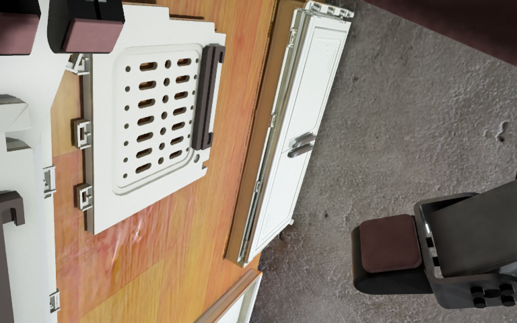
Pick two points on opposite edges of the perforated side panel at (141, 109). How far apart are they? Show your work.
Real size ≈ 21.5 cm
Opposite edges: (126, 217), (156, 4)
Size in pixels = √((156 − 126)² + (217 − 4)²) = 215 px
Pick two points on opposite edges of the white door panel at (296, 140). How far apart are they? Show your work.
Real size ≈ 44.0 cm
Opposite edges: (271, 240), (328, 17)
Size in pixels = √((328 − 271)² + (240 − 17)²) = 230 px
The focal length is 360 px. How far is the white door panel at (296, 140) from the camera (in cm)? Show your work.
Distance from the camera = focal length × real size ÷ size in pixels = 360 × 44.0 ÷ 230 = 68.9 cm
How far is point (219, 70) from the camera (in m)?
0.435
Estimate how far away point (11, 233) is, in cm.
22.4
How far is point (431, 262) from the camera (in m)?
0.127
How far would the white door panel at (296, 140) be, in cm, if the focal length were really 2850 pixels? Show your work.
Distance from the camera = focal length × real size ÷ size in pixels = 2850 × 44.0 ÷ 230 = 545.2 cm
